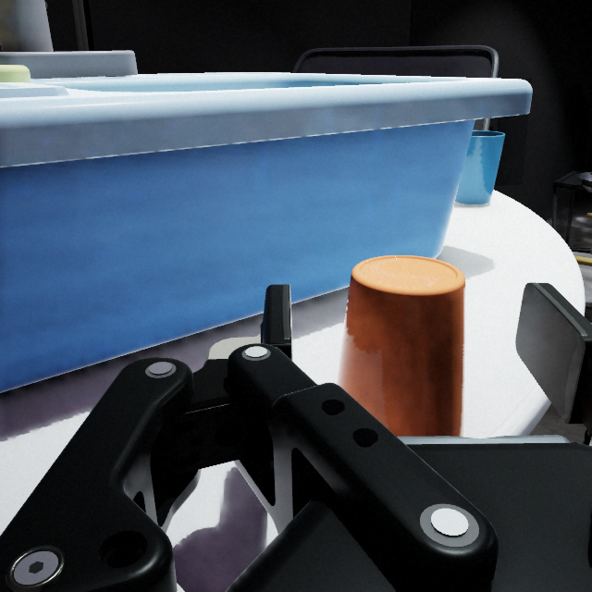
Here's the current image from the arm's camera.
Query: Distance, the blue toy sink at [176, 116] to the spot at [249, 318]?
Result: 10.5 centimetres
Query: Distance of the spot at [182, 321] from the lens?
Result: 23.8 centimetres
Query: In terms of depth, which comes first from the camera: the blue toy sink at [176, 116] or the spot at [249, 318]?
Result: The blue toy sink at [176, 116]
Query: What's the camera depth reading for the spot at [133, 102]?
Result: 18.1 centimetres
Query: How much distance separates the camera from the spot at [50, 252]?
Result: 19.5 centimetres
